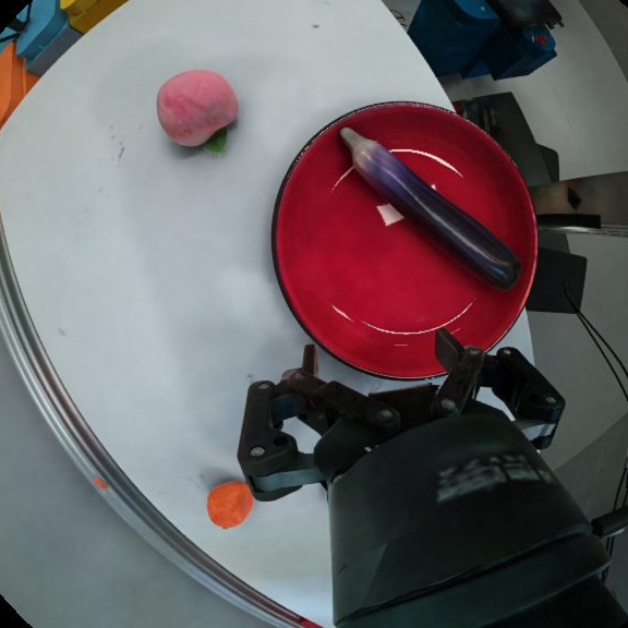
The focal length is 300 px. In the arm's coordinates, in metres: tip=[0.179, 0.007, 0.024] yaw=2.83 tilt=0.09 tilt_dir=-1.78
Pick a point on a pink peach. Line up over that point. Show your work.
Pink peach: pixel (212, 98)
Going straight down, the gripper lands at: (363, 319)
Error right in the image ≈ -0.101 m
Error up in the image ≈ 0.207 m
Image right, in the arm's axes = (cos(yaw), sin(yaw)) = (cos(2.83), sin(2.83)) = (-0.952, 0.307)
Image up, in the arm's axes = (-sin(yaw), cos(yaw)) = (-0.307, -0.952)
Move = error right · image right + error up · image up = -0.101 · (-0.952, 0.307) + 0.207 · (-0.307, -0.952) = (0.033, -0.228) m
New position = tip + move = (0.179, 0.007) + (0.033, -0.228) = (0.212, -0.221) m
Distance to move = √(0.033² + (-0.228)²) = 0.230 m
Already lined up (within 0.02 m)? 0.230 ≥ 0.02, so no
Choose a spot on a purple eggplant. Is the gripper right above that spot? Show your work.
Purple eggplant: pixel (401, 180)
Going straight down, the gripper lands at: (363, 319)
Error right in the image ≈ 0.038 m
Error up in the image ≈ 0.119 m
Image right, in the arm's axes = (cos(yaw), sin(yaw)) = (cos(2.83), sin(2.83)) = (-0.952, 0.307)
Image up, in the arm's axes = (-sin(yaw), cos(yaw)) = (-0.307, -0.952)
Move = error right · image right + error up · image up = 0.038 · (-0.952, 0.307) + 0.119 · (-0.307, -0.952) = (-0.073, -0.102) m
New position = tip + move = (0.179, 0.007) + (-0.073, -0.102) = (0.106, -0.095) m
Distance to move = √((-0.073)² + (-0.102)²) = 0.125 m
Lined up (within 0.02 m)? 0.125 ≥ 0.02, so no
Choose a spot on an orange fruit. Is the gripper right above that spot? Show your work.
Orange fruit: pixel (226, 507)
Going straight down, the gripper lands at: (363, 319)
Error right in the image ≈ -0.178 m
Error up in the image ≈ -0.199 m
Image right, in the arm's axes = (cos(yaw), sin(yaw)) = (cos(2.83), sin(2.83)) = (-0.952, 0.307)
Image up, in the arm's axes = (-sin(yaw), cos(yaw)) = (-0.307, -0.952)
Move = error right · image right + error up · image up = -0.178 · (-0.952, 0.307) + (-0.199) · (-0.307, -0.952) = (0.231, 0.135) m
New position = tip + move = (0.179, 0.007) + (0.231, 0.135) = (0.410, 0.142) m
Distance to move = √(0.231² + 0.135²) = 0.268 m
Lined up (within 0.02 m)? 0.268 ≥ 0.02, so no
